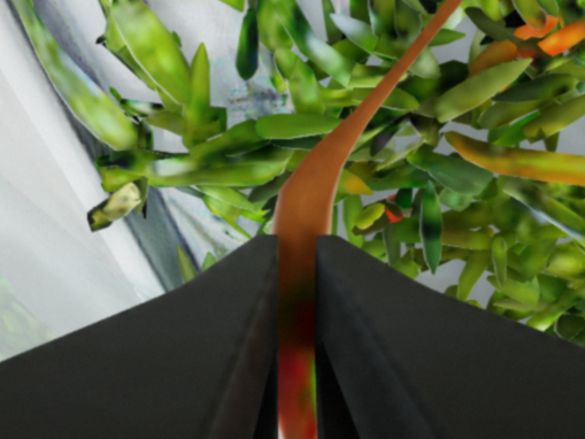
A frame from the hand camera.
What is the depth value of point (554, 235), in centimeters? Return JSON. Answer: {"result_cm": 24.3}
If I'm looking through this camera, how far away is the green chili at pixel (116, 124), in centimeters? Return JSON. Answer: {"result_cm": 23.2}
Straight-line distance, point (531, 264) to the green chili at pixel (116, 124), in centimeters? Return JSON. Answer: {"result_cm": 13.8}
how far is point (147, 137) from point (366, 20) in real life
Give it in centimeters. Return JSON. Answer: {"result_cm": 8.0}
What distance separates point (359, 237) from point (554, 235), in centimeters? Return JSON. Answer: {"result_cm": 6.2}
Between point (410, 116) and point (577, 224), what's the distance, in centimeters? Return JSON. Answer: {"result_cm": 5.9}
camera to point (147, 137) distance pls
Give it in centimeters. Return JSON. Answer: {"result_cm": 24.8}
